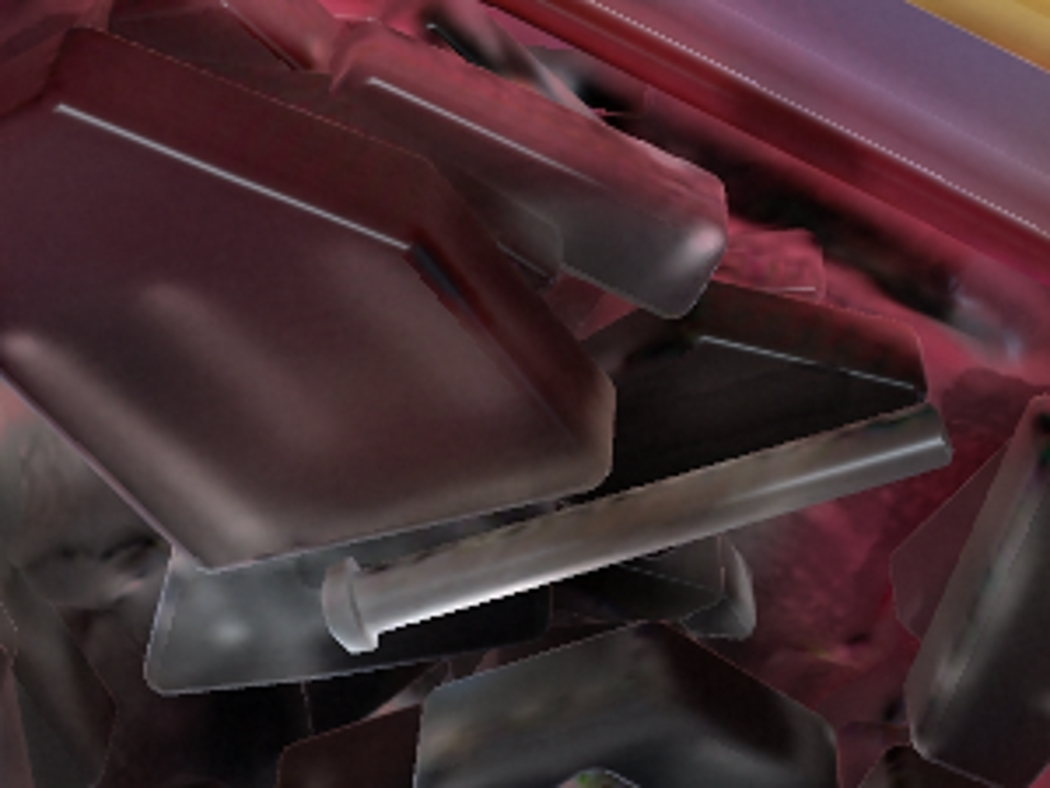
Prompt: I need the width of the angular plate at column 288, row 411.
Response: My estimate is 33 millimetres.

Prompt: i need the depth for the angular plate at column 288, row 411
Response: Estimated at 177 millimetres.

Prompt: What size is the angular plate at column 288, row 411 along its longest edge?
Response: I make the angular plate at column 288, row 411 about 47 millimetres.

